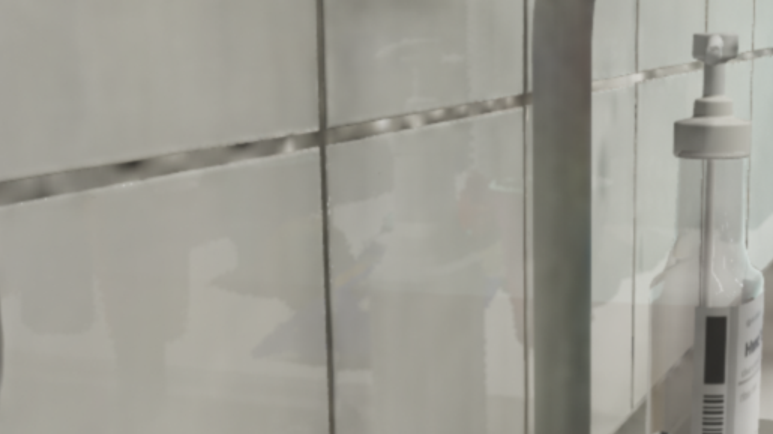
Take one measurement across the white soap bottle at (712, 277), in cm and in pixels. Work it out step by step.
Real size: about 5.2 cm
Endpoints: (654, 276), (763, 279)
Apparent size = sqrt((763 - 654)^2 + (279 - 276)^2) = 109 px
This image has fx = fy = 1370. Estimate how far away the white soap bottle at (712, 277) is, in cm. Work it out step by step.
Distance = focal length * real size / apparent size = 1370 * 5.2 / 109 = 65.4 cm
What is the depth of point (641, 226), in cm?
82.2
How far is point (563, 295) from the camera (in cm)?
40.5
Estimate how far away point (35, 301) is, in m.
0.309
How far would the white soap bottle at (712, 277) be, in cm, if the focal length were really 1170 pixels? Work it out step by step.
Distance = focal length * real size / apparent size = 1170 * 5.2 / 109 = 55.8 cm
